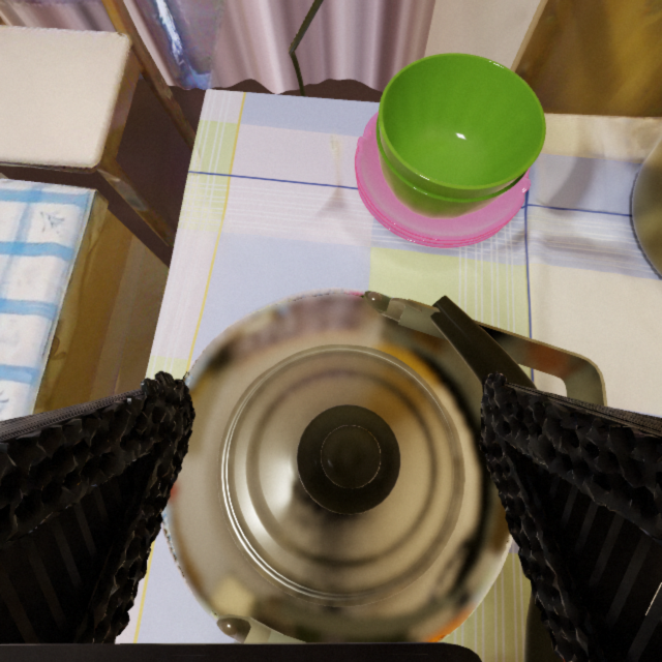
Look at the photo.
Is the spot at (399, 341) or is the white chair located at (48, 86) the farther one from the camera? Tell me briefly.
My answer is the white chair located at (48, 86).
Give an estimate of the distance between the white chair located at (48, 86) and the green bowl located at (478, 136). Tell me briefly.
My estimate is 104.2 cm.
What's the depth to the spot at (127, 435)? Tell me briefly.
Its depth is about 7.5 cm.
